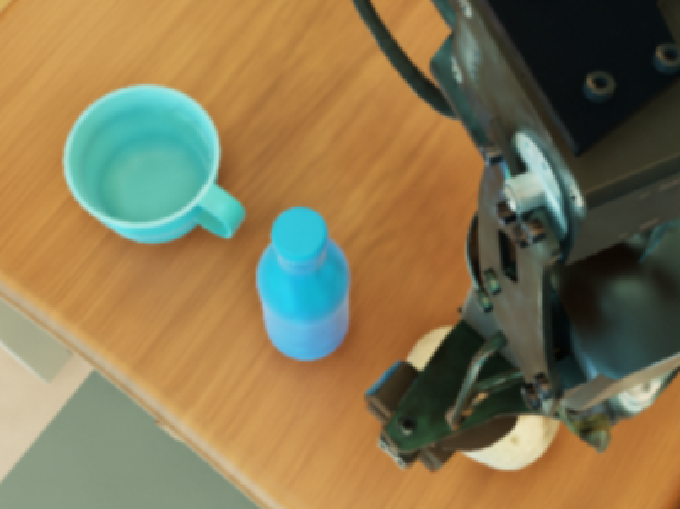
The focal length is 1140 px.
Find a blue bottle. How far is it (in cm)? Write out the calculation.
Pixel: (307, 285)
Edge pixels: (256, 283), (348, 283)
Span in the image = 348 - 256 = 92 px
True span ~ 3.1 cm
Depth = focal length * true span / span in the image = 1140 * 3.1 / 92 = 38.4 cm
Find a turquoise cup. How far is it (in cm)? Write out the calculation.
Pixel: (139, 137)
Edge pixels: (118, 89), (171, 240)
Span in the image = sqrt((171 - 118)**2 + (240 - 89)**2) = 160 px
True span ~ 6.2 cm
Depth = focal length * true span / span in the image = 1140 * 6.2 / 160 = 44.2 cm
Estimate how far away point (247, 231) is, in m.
0.462
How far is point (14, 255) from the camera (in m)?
0.457
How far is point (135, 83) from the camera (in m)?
0.487
